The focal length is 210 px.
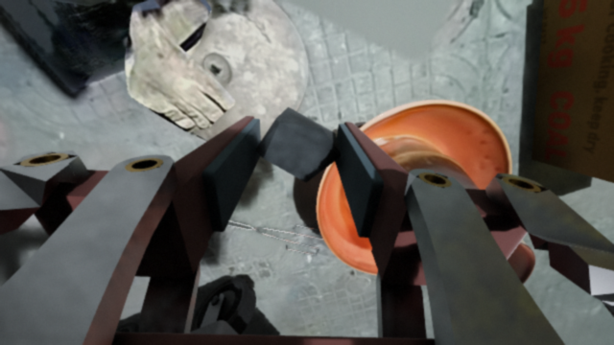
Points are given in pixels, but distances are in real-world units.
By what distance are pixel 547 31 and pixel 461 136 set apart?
0.342 metres

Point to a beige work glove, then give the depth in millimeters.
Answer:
(150,43), 295 millimeters

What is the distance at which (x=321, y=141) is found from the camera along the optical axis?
9.3 cm

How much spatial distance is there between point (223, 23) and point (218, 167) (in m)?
0.377

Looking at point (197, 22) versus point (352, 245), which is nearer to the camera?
point (197, 22)

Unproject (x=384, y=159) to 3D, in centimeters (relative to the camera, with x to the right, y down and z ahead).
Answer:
(2.4, -0.4, 6.3)

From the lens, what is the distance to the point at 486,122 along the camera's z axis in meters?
0.299

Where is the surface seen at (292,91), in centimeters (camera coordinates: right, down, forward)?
(-2.9, -15.7, 40.1)

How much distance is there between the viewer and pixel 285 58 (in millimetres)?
373

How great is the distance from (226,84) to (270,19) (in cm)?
13.1

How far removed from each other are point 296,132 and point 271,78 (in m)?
0.328

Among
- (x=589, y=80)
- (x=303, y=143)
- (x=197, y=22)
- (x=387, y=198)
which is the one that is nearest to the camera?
(x=387, y=198)

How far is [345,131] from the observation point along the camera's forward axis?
0.091m

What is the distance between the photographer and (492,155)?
0.337m

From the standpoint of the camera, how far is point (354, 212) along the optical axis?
6.7 cm

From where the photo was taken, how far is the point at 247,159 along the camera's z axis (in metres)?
0.082

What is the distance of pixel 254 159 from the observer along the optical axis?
96 millimetres
